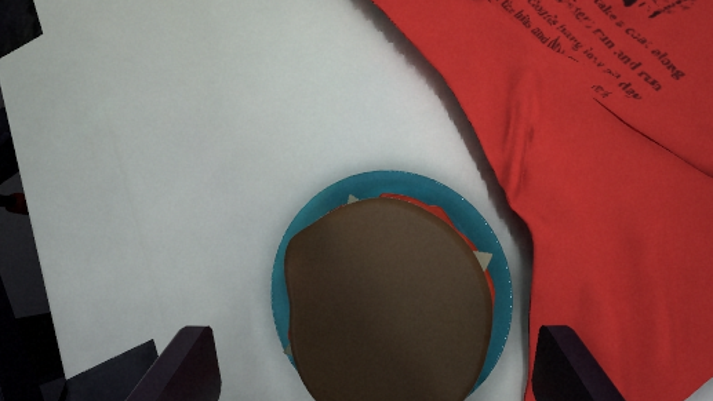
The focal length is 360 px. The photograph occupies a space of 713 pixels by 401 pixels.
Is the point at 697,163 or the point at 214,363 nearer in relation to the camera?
the point at 214,363

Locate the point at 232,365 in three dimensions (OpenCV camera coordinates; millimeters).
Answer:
(-56, 75, 171)

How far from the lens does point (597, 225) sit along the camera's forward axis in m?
0.138

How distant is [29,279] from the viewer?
1.162 m

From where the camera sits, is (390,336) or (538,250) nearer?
(390,336)

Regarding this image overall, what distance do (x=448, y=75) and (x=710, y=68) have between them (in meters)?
0.109

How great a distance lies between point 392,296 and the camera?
0.366 ft

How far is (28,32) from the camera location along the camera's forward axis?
22.1 cm

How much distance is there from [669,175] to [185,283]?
0.720ft

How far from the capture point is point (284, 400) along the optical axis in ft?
0.538

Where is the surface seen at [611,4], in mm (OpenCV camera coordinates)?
(115, -88, 149)

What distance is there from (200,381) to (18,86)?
0.234m

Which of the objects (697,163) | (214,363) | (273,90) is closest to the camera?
(214,363)

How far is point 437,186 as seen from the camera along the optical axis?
0.499ft

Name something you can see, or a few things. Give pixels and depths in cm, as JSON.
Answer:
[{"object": "burger patty", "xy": [366, 259], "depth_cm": 11.4}]

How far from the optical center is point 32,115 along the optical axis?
213 mm

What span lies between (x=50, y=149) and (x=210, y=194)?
3.97 inches

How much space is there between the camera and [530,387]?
140 mm
